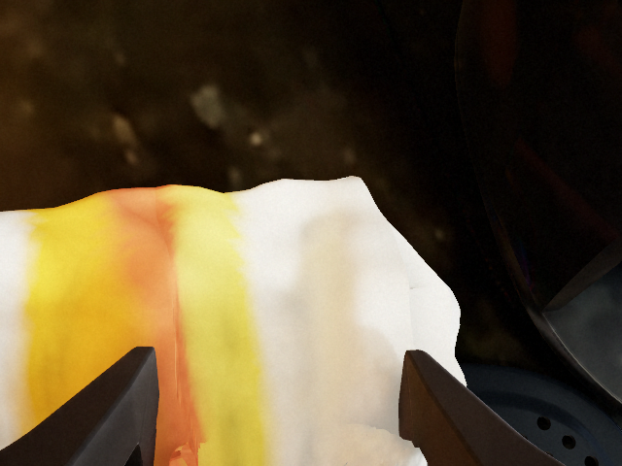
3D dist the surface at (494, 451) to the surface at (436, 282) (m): 0.064
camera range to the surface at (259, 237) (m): 0.150
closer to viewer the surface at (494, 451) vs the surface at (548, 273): surface at (494, 451)
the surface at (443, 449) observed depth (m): 0.086
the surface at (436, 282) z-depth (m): 0.138
